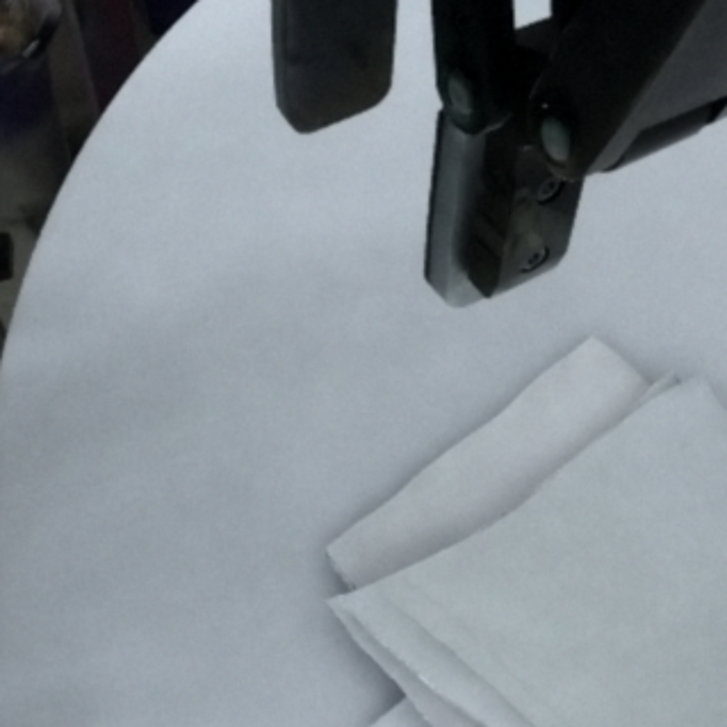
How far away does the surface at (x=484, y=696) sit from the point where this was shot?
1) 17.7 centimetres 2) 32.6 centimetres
2
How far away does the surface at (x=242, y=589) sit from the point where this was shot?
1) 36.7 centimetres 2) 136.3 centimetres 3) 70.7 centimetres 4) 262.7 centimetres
1
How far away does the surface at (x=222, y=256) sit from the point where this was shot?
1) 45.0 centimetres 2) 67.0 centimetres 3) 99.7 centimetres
1
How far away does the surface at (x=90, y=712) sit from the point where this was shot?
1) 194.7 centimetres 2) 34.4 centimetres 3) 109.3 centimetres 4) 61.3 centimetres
2
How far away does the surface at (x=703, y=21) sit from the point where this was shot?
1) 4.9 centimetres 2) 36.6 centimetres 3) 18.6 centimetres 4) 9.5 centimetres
4
